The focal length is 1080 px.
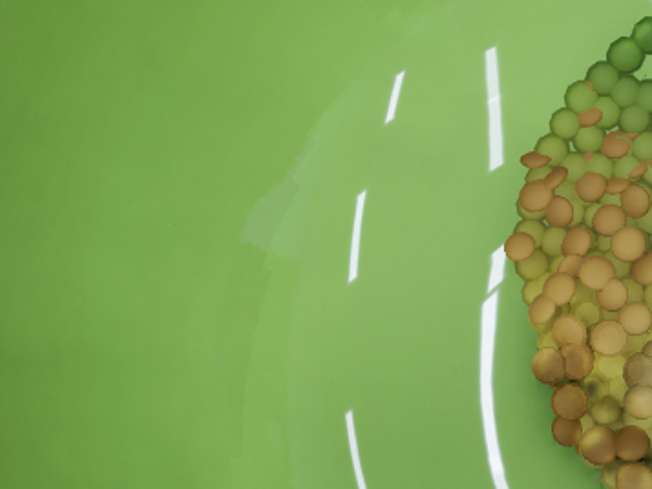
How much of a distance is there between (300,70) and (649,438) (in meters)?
0.08

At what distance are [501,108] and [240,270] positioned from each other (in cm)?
5.1

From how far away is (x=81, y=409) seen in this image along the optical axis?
0.15m

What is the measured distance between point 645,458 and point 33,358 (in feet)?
0.30

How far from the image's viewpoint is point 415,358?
179 millimetres

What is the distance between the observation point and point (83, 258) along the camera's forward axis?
0.16 metres

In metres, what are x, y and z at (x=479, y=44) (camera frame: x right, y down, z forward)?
(0.025, -0.033, 0.175)

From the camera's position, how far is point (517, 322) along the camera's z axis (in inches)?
7.04

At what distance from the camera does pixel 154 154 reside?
162mm

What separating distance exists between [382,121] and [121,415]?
0.204 ft

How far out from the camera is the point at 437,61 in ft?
0.58

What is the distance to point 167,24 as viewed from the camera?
0.16 m

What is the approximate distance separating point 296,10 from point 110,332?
56 millimetres

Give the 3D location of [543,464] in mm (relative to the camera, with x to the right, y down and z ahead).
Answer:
(35, 36, 172)

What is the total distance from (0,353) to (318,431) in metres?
0.05

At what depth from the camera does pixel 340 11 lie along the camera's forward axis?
169 millimetres

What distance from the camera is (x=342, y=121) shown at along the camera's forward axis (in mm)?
176

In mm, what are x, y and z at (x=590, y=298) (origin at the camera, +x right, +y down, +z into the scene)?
(44, 9, 175)
